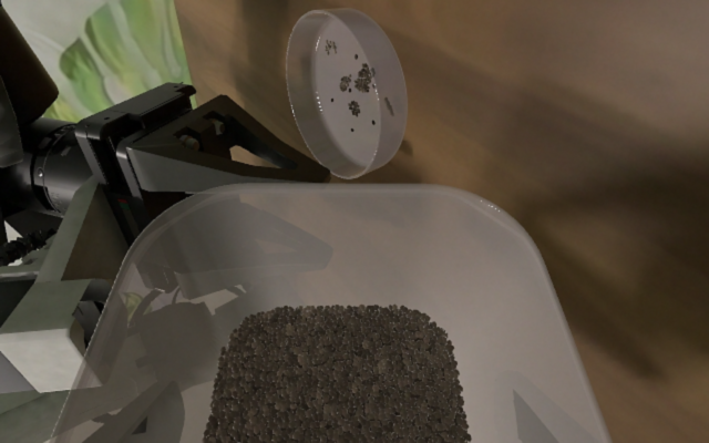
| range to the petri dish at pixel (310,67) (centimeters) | 24 |
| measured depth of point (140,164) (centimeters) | 16 |
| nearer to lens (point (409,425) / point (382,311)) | point (409,425) |
